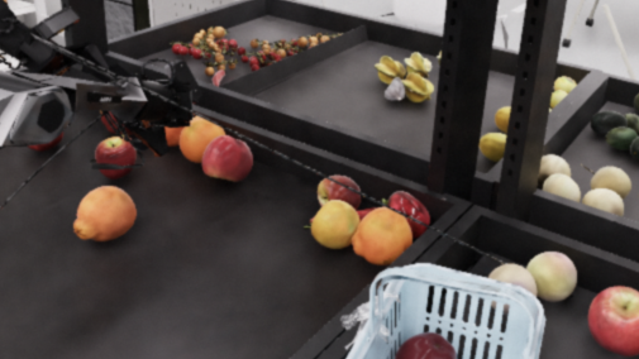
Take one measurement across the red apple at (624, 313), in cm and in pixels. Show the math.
Real size ≈ 9.5 cm
Opposite edges: (624, 287), (624, 356)
Apparent size = 356 − 287 = 69 px
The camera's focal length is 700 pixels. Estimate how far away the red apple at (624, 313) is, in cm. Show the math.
Depth = focal length × real size / apparent size = 700 × 9.5 / 69 = 96.4 cm
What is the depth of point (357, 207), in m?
1.365
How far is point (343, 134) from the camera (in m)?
1.491
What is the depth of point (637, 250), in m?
1.204
